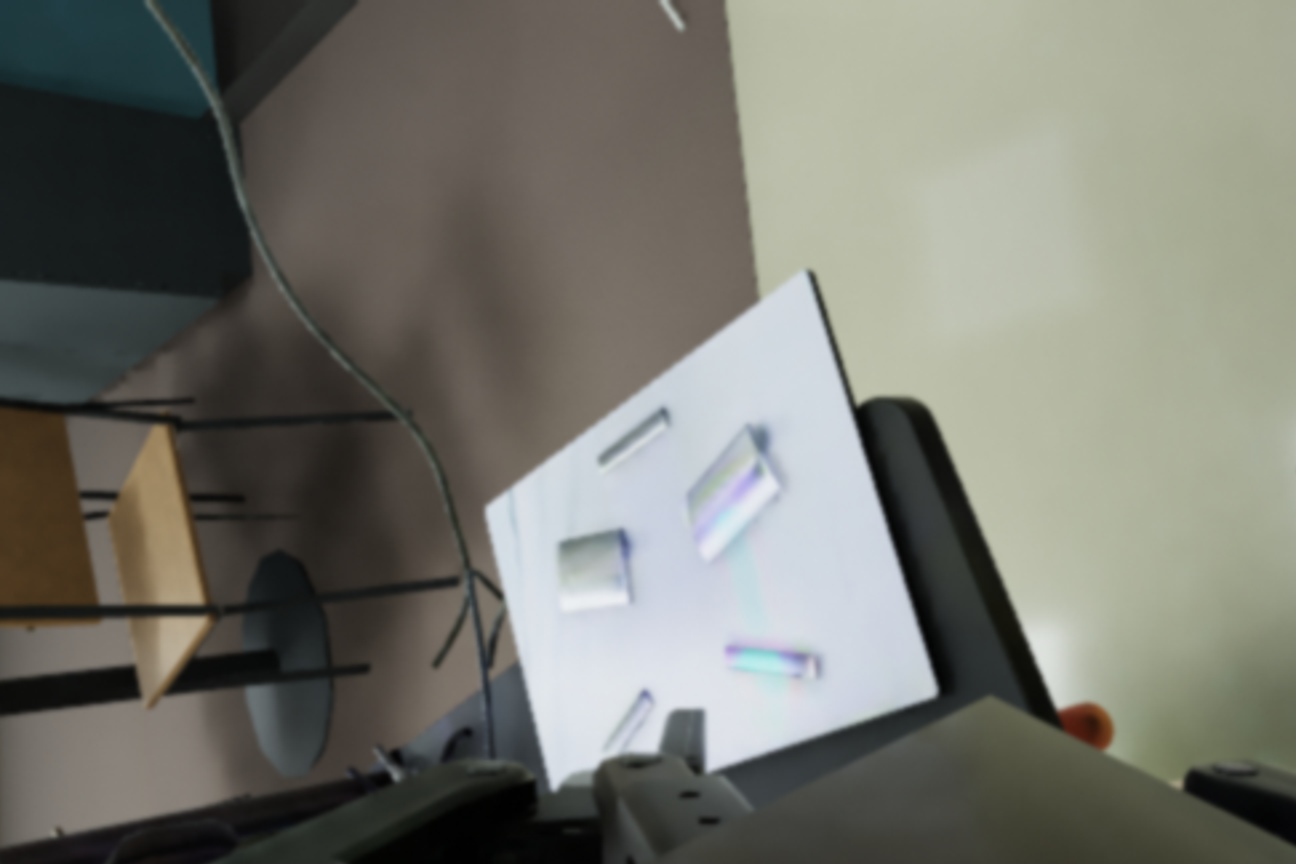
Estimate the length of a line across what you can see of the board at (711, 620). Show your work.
Actual size ~ 19.3 cm
Edges: (639, 392), (754, 757)
Size in the image = sqrt((754 - 639)**2 + (757 - 392)**2) = 383 px
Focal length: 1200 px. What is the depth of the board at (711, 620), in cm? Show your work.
Distance = focal length * actual size / size in the image = 1200 * 19.3 / 383 = 60.5 cm
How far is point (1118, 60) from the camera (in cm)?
125.2
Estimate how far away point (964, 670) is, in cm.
48.4
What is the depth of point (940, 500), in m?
0.488
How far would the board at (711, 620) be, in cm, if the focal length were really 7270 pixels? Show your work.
Distance = focal length * actual size / size in the image = 7270 * 19.3 / 383 = 366.3 cm
